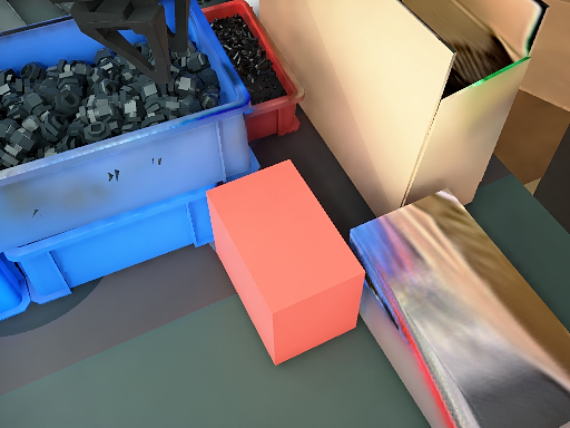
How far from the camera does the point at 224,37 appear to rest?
742mm

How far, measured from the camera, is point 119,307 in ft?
1.894

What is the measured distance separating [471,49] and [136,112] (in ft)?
0.978

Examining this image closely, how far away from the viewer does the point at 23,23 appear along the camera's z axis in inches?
31.86

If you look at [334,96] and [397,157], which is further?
[334,96]

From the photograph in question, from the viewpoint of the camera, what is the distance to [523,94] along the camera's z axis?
0.833 metres

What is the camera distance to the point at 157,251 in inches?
23.77

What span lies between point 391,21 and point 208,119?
16.0 centimetres

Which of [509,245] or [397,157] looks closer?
[397,157]

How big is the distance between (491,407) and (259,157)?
0.364 m

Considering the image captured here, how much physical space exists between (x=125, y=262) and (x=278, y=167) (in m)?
0.176

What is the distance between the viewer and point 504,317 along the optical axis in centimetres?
46.2

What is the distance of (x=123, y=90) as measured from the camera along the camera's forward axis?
0.557m

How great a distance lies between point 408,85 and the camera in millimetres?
491

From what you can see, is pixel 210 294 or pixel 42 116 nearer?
pixel 42 116

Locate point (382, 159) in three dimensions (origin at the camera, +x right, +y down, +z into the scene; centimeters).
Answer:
(8.8, -4.9, 57.0)

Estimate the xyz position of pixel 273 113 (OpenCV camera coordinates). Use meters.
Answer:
(-0.013, -0.108, 0.677)
